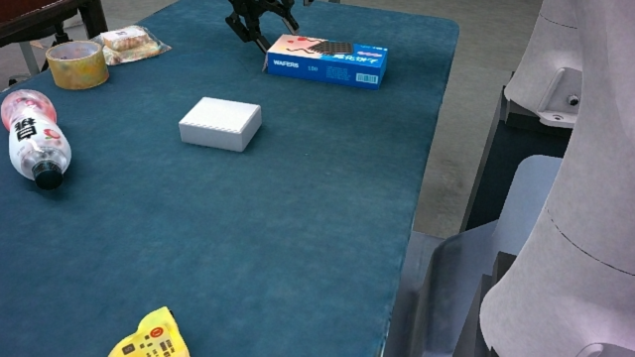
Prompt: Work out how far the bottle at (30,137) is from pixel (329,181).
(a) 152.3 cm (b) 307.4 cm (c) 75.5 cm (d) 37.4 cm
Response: d

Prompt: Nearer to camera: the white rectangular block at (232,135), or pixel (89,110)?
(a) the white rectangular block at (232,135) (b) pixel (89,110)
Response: a

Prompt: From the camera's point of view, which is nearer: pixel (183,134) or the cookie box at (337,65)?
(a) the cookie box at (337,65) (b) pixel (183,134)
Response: b

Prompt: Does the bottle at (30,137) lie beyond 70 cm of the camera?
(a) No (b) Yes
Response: a

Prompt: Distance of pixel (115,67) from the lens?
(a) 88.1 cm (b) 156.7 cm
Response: a

